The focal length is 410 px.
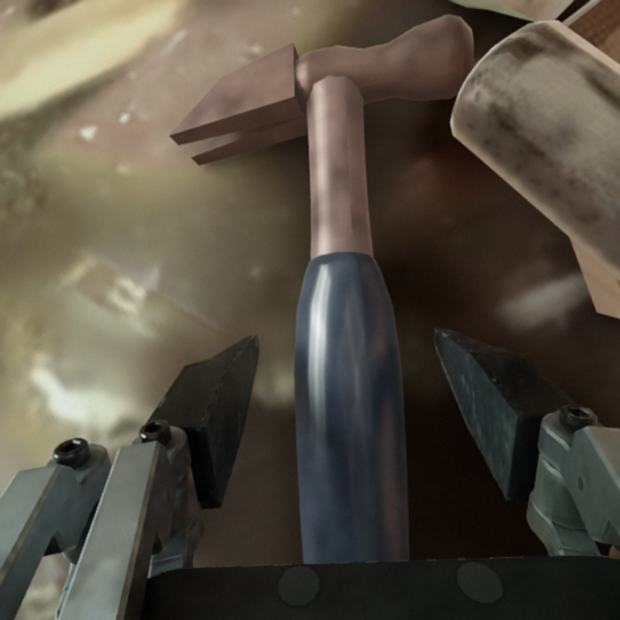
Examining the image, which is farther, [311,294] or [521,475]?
[311,294]

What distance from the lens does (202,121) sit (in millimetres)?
150

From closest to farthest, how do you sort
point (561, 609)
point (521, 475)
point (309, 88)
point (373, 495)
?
point (561, 609)
point (521, 475)
point (373, 495)
point (309, 88)

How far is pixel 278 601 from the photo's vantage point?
44 mm

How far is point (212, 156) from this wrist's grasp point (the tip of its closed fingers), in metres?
0.096

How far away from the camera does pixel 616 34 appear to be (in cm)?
11.7

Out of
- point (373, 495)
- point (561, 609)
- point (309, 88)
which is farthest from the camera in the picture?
point (309, 88)

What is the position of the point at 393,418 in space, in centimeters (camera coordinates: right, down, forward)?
(2.4, 3.1, 11.6)

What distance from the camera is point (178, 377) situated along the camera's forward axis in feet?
0.317

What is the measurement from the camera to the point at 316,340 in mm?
120

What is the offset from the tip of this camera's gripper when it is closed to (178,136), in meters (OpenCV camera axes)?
(-0.062, -0.075, 0.017)

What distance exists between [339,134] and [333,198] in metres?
0.023

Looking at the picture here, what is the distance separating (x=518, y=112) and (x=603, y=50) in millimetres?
46

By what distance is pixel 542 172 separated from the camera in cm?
10.2

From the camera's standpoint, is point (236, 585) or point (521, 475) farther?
point (521, 475)

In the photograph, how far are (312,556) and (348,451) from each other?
0.103ft

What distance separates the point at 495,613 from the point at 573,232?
0.318 ft

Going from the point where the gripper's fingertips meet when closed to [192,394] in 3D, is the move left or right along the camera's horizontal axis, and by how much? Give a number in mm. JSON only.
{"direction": "left", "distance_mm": 38}

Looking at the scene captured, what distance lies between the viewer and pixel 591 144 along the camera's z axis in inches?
3.65

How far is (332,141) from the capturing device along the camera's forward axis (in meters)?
0.136

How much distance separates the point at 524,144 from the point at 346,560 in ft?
0.379

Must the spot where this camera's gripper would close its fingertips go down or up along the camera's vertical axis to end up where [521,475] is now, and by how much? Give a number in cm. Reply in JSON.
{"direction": "down", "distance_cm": 2.3}

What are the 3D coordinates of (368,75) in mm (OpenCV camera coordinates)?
(20, -81, 141)

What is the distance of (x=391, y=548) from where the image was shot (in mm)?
109

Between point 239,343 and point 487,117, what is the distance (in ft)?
0.301

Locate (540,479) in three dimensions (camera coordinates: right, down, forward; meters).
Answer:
(0.041, 0.030, 0.072)
